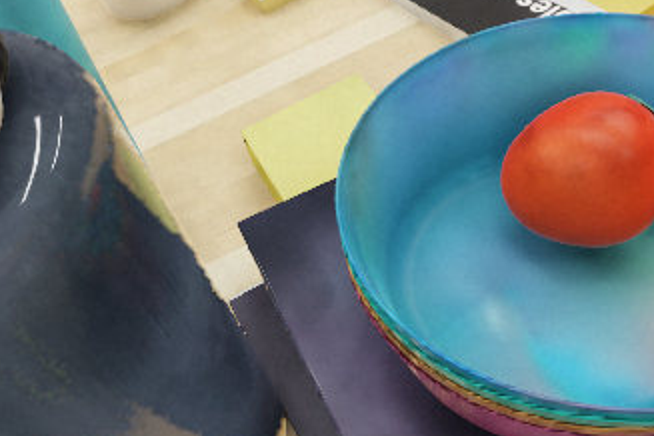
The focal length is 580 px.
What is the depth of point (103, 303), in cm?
11.4
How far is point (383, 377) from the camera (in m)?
0.20
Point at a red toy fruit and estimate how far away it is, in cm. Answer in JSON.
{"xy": [585, 193], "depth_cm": 15.4}
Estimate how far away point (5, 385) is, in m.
0.11
